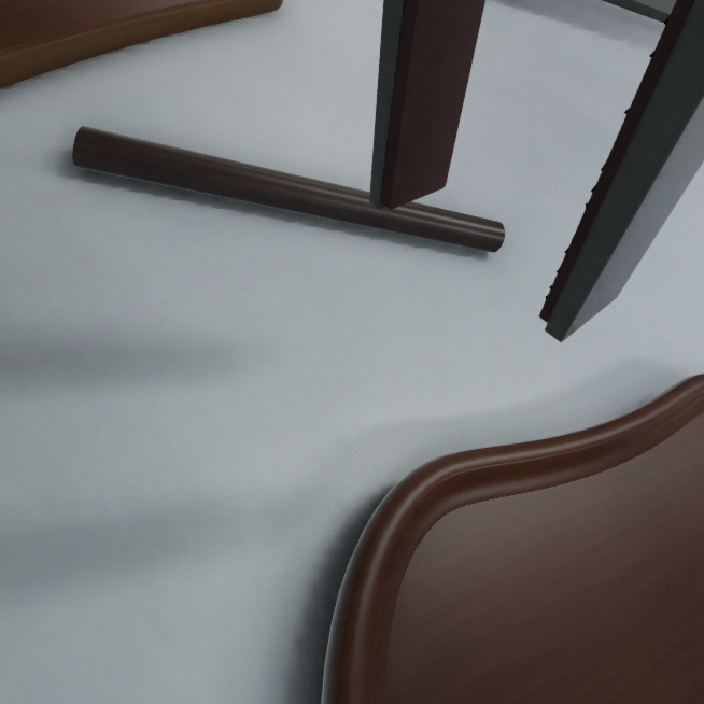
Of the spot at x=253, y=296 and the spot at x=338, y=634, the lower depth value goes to the spot at x=338, y=634.
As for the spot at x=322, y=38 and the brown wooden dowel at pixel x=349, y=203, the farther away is the spot at x=322, y=38.
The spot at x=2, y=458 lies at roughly 13cm from the camera.
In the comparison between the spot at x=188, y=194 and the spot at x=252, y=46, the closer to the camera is the spot at x=188, y=194.
